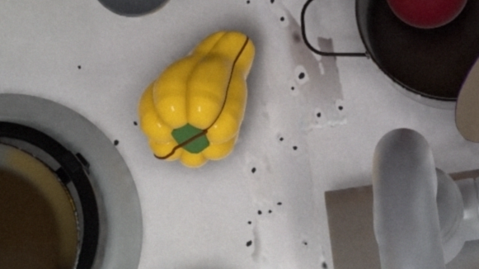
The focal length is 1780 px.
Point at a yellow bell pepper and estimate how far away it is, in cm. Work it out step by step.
Location: (201, 126)
Edge pixels: (180, 161), (205, 37)
Span in the image = sqrt((205 - 180)**2 + (161 - 37)**2) = 126 px
Physical span ~ 5.6 cm
Depth = focal length * physical span / span in the image = 1780 * 5.6 / 126 = 79.1 cm
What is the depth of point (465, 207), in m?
0.74
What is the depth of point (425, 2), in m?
0.78
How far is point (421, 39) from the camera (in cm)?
80.8
